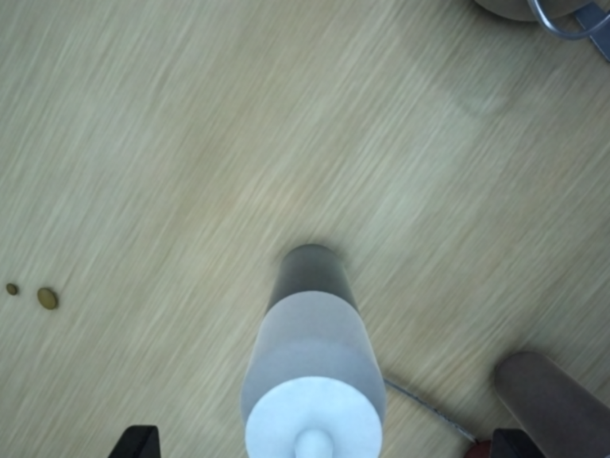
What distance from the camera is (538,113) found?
22.4 cm

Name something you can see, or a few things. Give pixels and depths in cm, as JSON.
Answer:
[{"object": "squeeze bottle", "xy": [315, 286], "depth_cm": 15.0}]

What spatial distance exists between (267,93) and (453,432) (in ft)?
0.963

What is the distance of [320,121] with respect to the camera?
0.225 meters

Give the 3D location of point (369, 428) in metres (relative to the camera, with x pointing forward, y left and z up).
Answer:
(0.095, -0.018, -0.056)

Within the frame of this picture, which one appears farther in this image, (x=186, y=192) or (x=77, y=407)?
(x=77, y=407)

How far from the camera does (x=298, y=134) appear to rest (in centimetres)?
22.6

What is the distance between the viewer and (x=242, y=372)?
0.855 ft

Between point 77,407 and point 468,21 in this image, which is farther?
point 77,407

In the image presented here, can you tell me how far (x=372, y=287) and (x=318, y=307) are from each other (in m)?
0.128

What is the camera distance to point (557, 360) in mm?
259

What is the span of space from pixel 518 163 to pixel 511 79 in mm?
54

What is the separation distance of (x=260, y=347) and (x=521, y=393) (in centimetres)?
20.8

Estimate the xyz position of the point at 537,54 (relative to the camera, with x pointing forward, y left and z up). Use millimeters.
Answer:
(217, -149, 112)

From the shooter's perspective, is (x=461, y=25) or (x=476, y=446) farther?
(x=476, y=446)

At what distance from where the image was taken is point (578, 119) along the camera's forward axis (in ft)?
0.737

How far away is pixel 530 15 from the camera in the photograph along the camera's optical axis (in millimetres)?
192

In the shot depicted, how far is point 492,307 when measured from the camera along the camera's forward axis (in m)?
0.250
